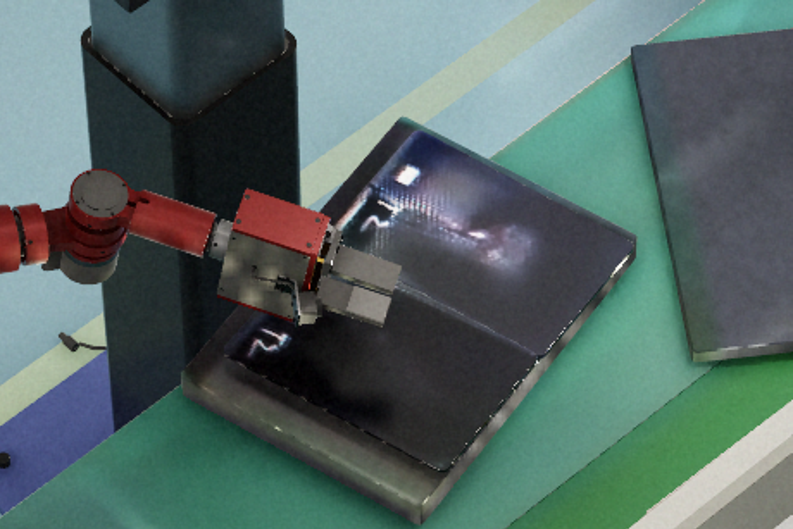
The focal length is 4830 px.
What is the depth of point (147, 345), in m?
5.177
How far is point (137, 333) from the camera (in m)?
5.180
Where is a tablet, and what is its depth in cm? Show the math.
Position in the image: (452, 209)
Opposite edges: (369, 181), (591, 303)
Apparent span = √((591 − 369)² + (303 − 181)²) = 253 px
Physical span ≈ 25.8 cm
Depth = focal length × physical span / apparent span = 4830 × 25.8 / 253 = 492.5 cm
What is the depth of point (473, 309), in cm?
462.2
